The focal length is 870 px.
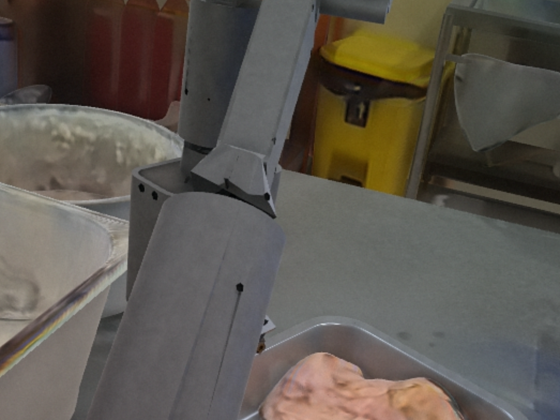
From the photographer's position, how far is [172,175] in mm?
477

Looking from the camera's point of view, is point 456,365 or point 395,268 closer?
point 456,365

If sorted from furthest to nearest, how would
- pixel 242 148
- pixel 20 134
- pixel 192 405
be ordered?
pixel 20 134 > pixel 242 148 > pixel 192 405

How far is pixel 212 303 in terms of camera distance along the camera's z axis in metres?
0.316

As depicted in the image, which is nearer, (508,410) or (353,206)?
(508,410)

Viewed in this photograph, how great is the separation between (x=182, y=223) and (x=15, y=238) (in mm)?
362

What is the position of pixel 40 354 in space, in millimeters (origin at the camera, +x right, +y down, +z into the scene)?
(-144, 86, 523)

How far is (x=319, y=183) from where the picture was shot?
1.126 m

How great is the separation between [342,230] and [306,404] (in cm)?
36.1

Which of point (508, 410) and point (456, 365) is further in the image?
point (456, 365)

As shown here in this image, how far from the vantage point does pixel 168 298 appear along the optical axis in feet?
1.035

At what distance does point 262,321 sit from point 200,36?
0.173 metres

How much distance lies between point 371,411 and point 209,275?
0.375 metres

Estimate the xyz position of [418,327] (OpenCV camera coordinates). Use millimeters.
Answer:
(133, 113, 831)

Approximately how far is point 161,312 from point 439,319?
57.7 cm

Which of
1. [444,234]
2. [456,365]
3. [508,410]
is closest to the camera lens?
[508,410]

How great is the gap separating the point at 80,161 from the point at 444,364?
0.427 meters

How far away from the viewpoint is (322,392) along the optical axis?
68.2 cm

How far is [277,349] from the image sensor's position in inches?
27.18

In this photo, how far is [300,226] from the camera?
1002mm

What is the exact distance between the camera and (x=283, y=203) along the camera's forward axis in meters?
1.056

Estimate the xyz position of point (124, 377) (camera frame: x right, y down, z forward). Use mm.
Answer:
(-54, 58, 304)

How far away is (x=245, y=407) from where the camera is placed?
672 mm
